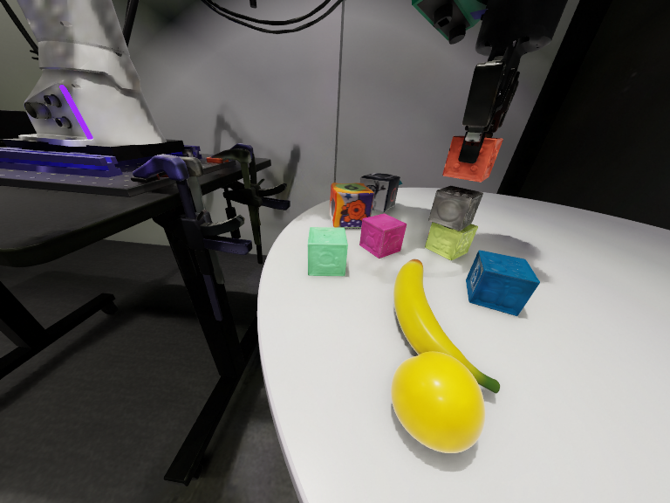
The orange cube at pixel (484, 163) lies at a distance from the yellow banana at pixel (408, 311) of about 23 cm.
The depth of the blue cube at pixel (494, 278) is 26 cm.
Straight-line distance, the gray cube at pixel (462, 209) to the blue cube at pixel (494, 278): 12 cm.
